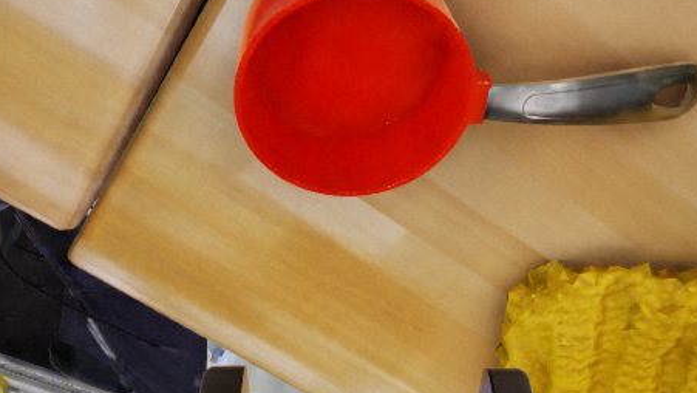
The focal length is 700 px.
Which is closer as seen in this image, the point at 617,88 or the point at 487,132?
the point at 617,88

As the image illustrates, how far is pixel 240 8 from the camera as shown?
0.24m

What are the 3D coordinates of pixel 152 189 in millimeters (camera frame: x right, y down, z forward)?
(-84, -3, 300)

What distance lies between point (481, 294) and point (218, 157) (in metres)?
0.13

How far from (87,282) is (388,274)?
382 millimetres

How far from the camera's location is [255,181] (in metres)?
0.29

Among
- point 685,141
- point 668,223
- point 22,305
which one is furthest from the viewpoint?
point 22,305

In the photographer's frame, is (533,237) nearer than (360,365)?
Yes

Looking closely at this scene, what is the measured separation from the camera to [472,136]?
0.853ft

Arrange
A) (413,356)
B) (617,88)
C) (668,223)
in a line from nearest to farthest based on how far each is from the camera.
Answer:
1. (617,88)
2. (668,223)
3. (413,356)

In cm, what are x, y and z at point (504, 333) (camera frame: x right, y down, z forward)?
(6.5, 5.7, 29.6)

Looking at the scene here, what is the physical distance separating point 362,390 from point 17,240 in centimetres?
39.6

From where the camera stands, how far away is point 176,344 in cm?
62.9

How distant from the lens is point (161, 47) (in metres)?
0.26

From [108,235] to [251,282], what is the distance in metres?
0.07

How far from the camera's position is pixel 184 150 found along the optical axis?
285 millimetres

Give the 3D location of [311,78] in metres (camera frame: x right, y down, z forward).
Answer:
(-0.013, -0.041, 0.241)

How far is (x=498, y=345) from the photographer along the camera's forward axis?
0.32 metres

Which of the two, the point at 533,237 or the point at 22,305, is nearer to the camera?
the point at 533,237

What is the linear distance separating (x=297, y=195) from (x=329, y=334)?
3.22 inches

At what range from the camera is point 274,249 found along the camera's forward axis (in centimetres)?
30.9

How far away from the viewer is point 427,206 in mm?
282

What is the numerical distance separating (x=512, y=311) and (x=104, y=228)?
184 mm
